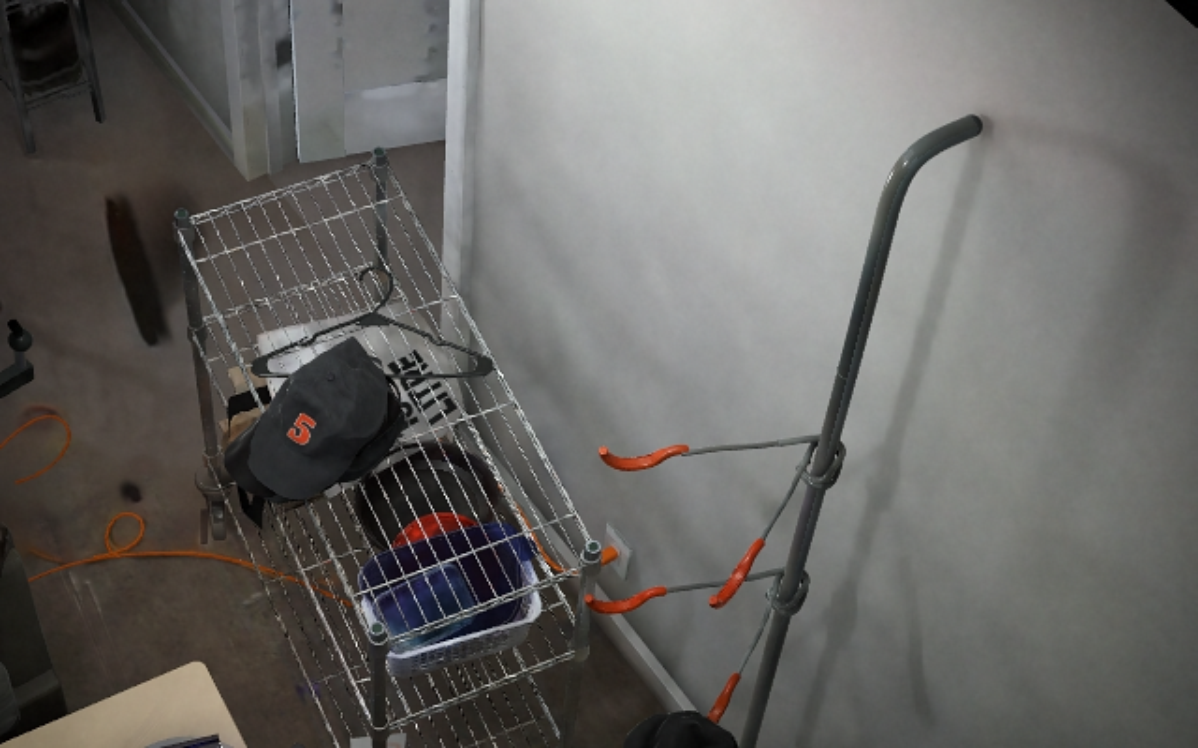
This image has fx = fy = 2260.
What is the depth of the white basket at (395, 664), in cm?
385.2
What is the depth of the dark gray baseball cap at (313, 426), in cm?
367.2
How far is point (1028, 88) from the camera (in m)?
2.670
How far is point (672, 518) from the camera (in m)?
4.173
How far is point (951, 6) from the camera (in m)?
2.723
